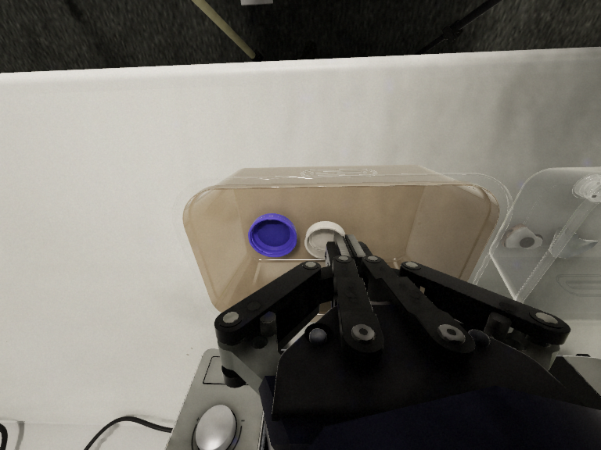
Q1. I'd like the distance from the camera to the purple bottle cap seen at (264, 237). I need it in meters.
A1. 0.190 metres

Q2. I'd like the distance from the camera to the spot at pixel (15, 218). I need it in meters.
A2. 0.193 metres

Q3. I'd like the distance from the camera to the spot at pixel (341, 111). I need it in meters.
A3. 0.142 metres

